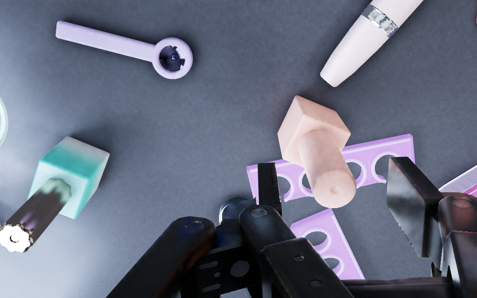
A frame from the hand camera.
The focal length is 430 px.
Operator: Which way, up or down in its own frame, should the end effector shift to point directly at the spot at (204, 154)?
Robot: In the gripper's own frame, the vertical direction toward the spot at (204, 154) is down.
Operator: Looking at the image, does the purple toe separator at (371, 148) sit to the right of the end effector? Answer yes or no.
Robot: yes
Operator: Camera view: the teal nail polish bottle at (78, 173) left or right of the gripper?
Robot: Should be left.
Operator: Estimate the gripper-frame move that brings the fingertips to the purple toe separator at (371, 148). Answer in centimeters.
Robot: Move 3.6 centimeters to the right, 1.3 centimeters down and 7.0 centimeters forward.
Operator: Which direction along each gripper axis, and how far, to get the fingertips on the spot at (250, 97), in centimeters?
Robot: The TCP reaches the spot at (250, 97) after a tool-frame translation of 3.2 centimeters to the left, 1.4 centimeters up and 7.8 centimeters forward.
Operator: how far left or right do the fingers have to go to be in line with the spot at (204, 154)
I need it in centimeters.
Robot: Estimate: 5.9 centimeters to the left.
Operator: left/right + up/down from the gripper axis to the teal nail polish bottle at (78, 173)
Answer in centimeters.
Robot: The in-plane displacement from the gripper axis to the teal nail polish bottle at (78, 173) amounts to 11.9 centimeters to the left and 1.7 centimeters down.
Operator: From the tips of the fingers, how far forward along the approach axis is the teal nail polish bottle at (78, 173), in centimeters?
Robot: Roughly 4.1 centimeters.
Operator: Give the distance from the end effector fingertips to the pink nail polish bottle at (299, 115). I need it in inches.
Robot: My estimate: 1.9 inches.
